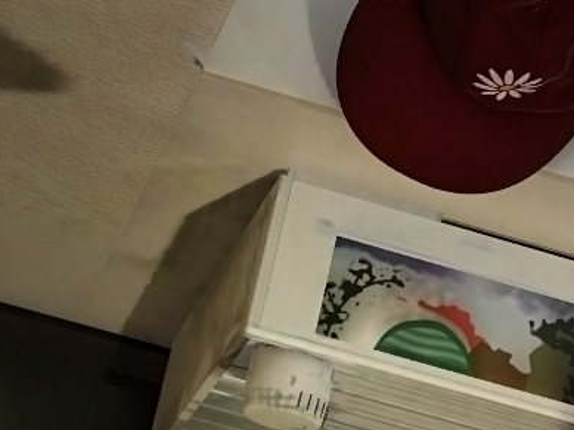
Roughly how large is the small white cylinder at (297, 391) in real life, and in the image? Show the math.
Actual size ≈ 6.1 cm
Endpoints: (246, 380), (329, 399)
Size in pixels = √((329 - 246)² + (399 - 380)²) = 85 px
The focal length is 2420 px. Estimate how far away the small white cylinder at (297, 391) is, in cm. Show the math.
Depth = focal length × actual size / size in pixels = 2420 × 6.1 / 85 = 173.7 cm
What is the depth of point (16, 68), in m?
1.690
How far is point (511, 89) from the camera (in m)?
1.525
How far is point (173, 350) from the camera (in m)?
2.162
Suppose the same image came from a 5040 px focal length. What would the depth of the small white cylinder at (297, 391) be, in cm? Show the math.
Depth = focal length × actual size / size in pixels = 5040 × 6.1 / 85 = 361.7 cm
